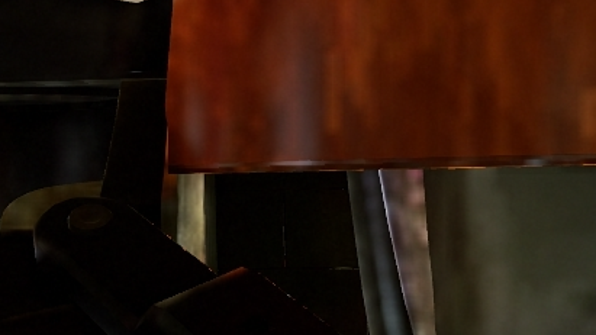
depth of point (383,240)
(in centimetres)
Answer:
23.9 cm.
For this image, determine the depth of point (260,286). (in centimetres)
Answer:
9.8 cm.
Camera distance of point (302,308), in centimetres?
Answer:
9.6 cm.
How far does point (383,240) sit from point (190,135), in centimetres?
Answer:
11.2 cm.
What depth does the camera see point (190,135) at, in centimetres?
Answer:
13.3 cm.
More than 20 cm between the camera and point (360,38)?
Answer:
No.
